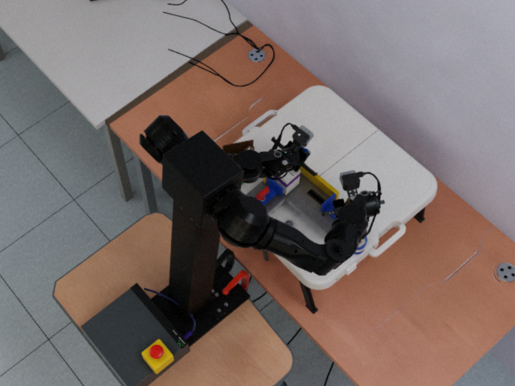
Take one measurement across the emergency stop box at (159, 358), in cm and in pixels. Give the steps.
Actual span ≈ 7.3 cm
Endpoints: (149, 346), (166, 366)
Span in pixels = √((166 - 149)² + (366 - 346)²) = 26 px
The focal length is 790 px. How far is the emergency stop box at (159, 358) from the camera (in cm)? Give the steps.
Distance = focal length · actual span / span in pixels = 790 · 7.3 / 26 = 221.8 cm
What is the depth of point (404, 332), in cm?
232.1
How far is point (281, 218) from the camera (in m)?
2.30
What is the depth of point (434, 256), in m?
2.44
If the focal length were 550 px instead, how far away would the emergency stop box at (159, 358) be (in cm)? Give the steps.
Distance = focal length · actual span / span in pixels = 550 · 7.3 / 26 = 154.4 cm
